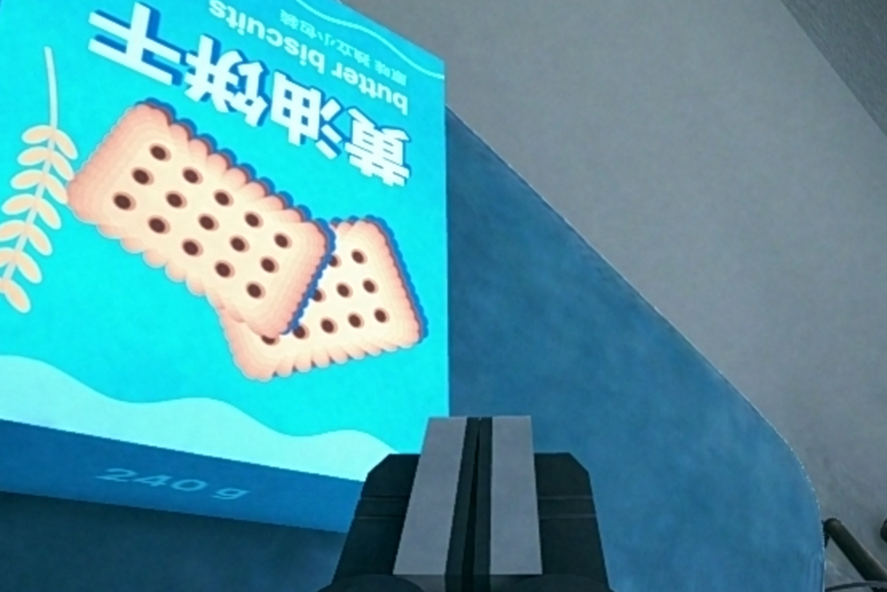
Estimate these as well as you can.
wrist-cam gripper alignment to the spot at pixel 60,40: 10.6 cm to the left / 4.9 cm up
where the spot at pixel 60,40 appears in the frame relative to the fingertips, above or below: above
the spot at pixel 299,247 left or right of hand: left
